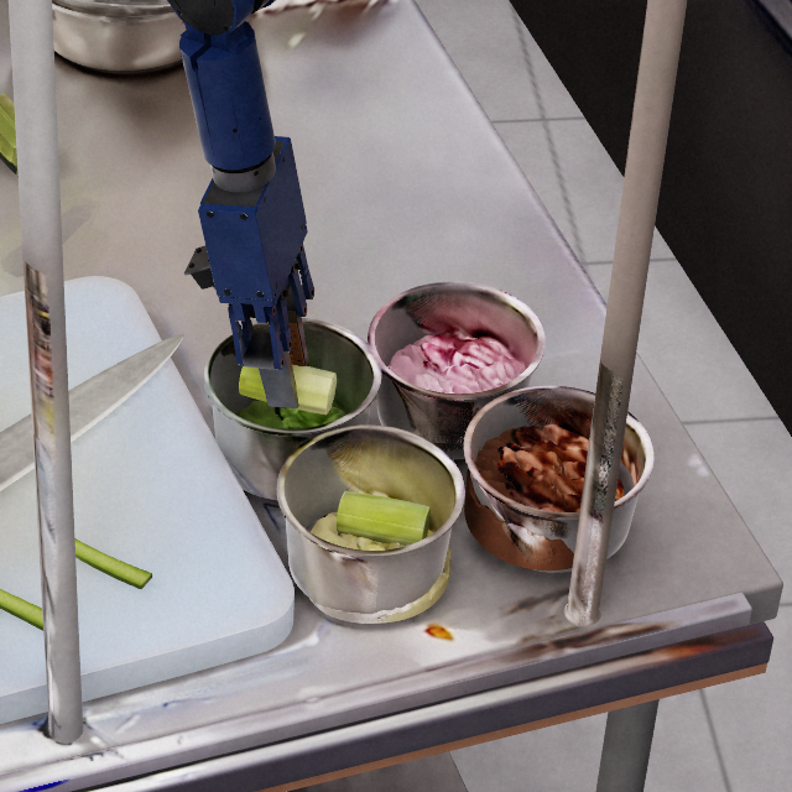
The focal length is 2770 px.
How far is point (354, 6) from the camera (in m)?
2.51
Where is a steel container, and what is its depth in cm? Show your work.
Pixel: (349, 582)
Edges: (359, 425), (391, 609)
Span in the image = √((391 - 359)² + (609 - 425)²) = 187 px
Real span ≈ 13.6 cm
Distance = focal length · real span / span in the image = 2770 · 13.6 / 187 = 201.5 cm
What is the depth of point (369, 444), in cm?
199.0
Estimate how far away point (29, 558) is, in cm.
194.9
